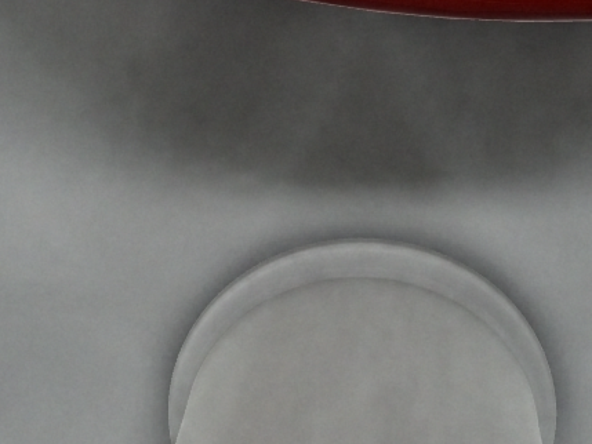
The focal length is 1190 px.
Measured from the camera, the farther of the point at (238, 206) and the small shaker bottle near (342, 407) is the point at (238, 206).
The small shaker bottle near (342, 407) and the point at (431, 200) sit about 4 centimetres from each other.
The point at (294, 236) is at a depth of 13 centimetres.
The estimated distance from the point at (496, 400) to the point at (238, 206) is 4 centimetres.
